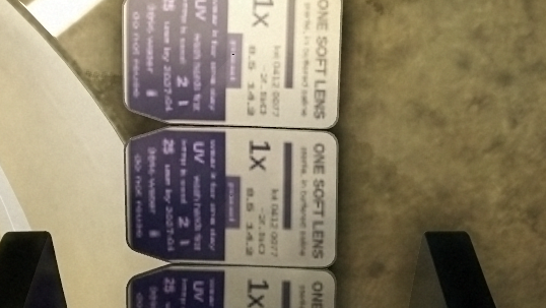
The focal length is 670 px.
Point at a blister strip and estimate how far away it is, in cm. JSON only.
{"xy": [177, 176], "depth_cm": 14.0}
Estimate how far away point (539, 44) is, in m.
0.146
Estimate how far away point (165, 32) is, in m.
0.136
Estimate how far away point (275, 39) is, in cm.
13.5
